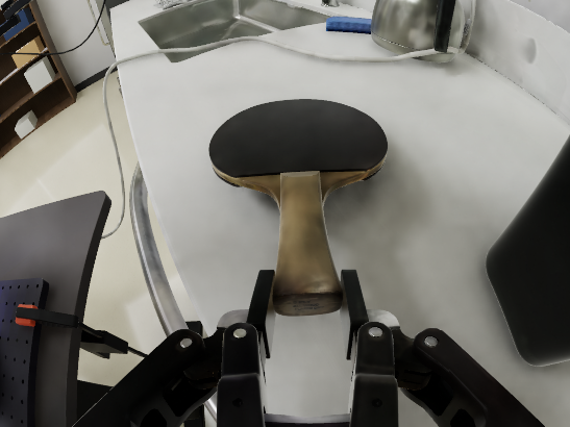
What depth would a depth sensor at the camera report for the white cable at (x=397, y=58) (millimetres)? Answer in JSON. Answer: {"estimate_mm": 370}
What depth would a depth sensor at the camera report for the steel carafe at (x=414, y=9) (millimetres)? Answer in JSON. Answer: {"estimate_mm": 313}
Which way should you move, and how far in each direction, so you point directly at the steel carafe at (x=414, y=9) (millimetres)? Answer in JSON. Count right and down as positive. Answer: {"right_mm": 161, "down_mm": -248}
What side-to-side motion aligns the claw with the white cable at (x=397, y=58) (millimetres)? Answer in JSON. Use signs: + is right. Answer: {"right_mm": 140}
